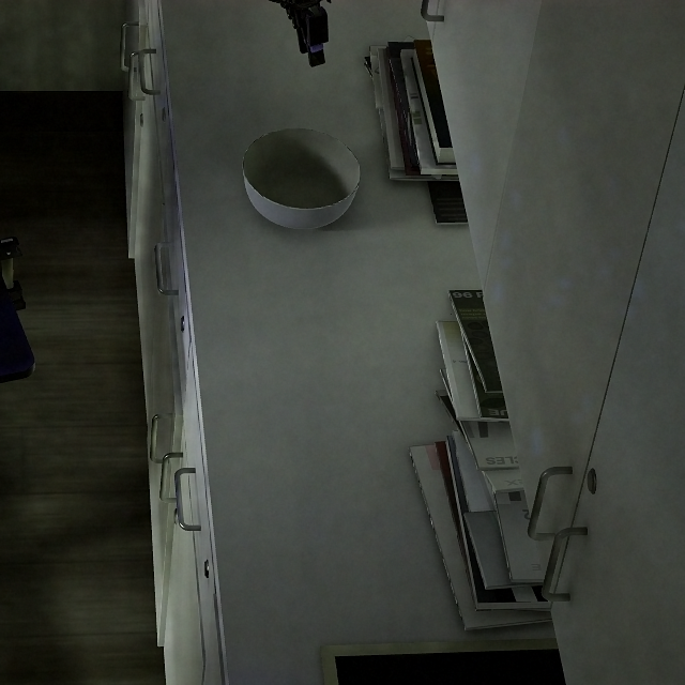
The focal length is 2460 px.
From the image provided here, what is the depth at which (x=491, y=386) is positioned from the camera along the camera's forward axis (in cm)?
324.6

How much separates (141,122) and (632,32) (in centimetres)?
220.4

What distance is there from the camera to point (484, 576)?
3.037m

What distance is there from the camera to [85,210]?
15.648 ft

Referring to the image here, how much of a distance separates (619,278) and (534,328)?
0.339 meters

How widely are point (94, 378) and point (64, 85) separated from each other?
69.6cm

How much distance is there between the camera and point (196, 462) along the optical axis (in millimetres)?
3360

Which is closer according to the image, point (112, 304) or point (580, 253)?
point (580, 253)

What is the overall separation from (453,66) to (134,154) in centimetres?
149.3

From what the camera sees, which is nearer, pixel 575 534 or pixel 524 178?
pixel 575 534

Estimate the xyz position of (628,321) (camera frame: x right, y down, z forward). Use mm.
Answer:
(253, -18, 2177)

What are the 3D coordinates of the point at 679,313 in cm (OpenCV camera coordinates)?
(27.6, -2.4, 202.0)

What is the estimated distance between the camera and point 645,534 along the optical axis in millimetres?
2130

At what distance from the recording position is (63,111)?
4.895 metres

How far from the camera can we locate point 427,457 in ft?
10.657

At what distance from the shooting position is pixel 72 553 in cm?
418.1

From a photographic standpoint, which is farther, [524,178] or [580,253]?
[524,178]
